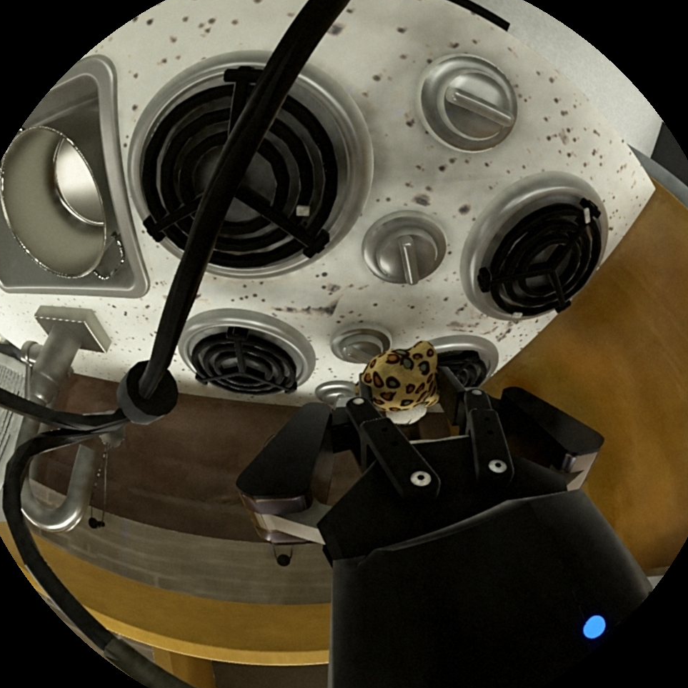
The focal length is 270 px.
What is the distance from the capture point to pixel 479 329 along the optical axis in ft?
0.72

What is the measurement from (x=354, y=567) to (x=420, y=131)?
0.528 feet

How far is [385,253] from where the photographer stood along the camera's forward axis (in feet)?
0.47

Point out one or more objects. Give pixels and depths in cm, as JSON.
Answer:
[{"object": "stove knob", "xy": [484, 106], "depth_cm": 7.0}, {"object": "silver pot", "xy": [73, 245], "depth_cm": 14.3}]

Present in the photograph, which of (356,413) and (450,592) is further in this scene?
(356,413)

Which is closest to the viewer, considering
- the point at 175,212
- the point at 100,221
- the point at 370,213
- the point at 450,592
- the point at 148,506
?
the point at 450,592

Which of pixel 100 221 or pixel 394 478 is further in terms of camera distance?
pixel 100 221

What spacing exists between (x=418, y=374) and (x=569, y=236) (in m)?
0.14

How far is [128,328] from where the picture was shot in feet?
0.65

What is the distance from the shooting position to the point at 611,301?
142mm

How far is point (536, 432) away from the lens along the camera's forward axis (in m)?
0.09

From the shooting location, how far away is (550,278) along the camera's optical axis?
15.0cm

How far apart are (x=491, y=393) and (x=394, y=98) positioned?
1.011 feet

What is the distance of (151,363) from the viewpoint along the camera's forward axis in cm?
6.2

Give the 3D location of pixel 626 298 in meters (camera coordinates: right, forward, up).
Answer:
(0.223, 0.127, 0.038)

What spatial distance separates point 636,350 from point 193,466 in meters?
0.44

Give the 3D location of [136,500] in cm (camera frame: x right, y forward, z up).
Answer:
(-23.7, 20.7, -17.7)

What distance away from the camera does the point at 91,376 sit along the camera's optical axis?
269mm
